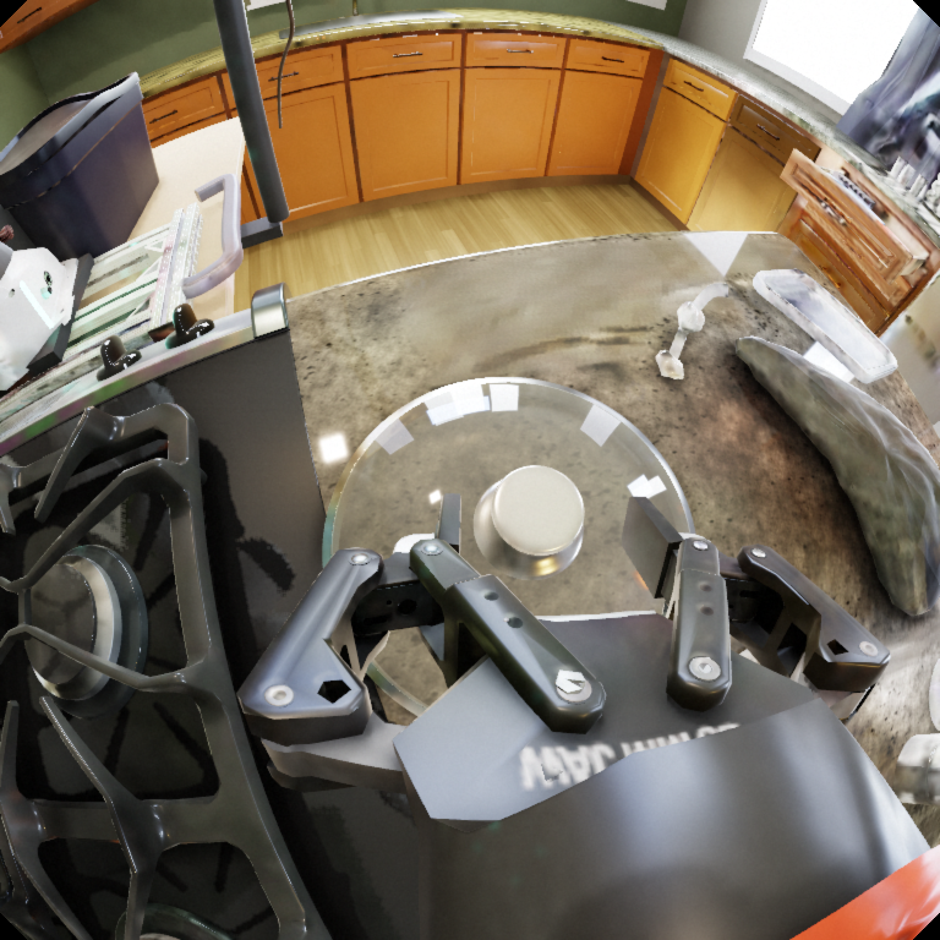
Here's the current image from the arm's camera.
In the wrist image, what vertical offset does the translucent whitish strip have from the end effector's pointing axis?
77 mm up
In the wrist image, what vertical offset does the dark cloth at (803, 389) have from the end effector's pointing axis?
39 mm up
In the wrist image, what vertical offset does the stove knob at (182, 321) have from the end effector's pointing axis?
83 mm up
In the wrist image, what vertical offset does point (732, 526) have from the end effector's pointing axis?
39 mm down
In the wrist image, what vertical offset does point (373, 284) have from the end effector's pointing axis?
95 mm up
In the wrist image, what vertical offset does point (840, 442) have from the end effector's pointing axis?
8 mm up
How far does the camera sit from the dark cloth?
254 mm
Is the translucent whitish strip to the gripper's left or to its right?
Right
